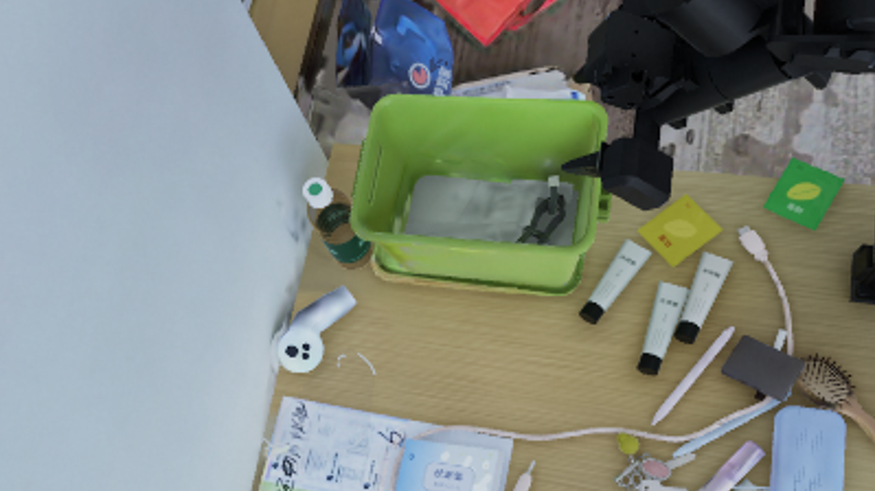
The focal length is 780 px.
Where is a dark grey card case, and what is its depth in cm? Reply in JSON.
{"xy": [775, 369], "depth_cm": 87.1}
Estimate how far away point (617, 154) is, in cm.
62.1
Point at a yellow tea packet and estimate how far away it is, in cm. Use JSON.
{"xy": [663, 233], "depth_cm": 95.9}
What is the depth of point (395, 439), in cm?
95.6
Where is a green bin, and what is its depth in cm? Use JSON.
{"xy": [468, 152], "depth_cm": 97.0}
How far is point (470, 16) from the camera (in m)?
1.93
